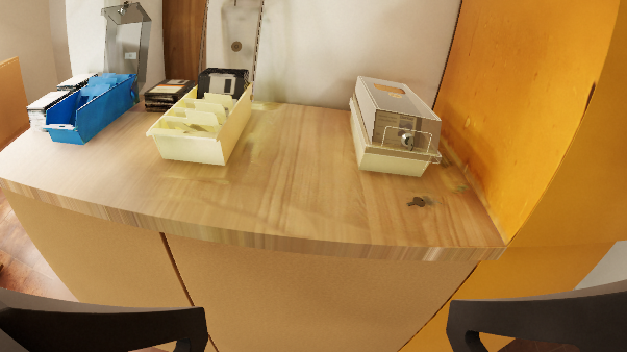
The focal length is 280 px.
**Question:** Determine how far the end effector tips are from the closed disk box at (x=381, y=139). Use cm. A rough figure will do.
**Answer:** 33 centimetres

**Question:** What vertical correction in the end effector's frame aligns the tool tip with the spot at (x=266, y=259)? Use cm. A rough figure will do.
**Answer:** down: 6 centimetres

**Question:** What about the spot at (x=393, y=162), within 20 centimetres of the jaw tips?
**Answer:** no

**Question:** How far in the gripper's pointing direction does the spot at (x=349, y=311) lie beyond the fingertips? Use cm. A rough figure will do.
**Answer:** 39 centimetres

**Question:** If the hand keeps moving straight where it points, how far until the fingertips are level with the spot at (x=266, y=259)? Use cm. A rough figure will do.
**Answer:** 29 centimetres

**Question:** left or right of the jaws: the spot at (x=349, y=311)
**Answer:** right

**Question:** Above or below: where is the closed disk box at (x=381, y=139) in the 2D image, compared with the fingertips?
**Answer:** above

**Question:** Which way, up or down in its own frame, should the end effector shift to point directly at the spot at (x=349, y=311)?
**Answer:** down

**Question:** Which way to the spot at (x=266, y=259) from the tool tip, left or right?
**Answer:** left

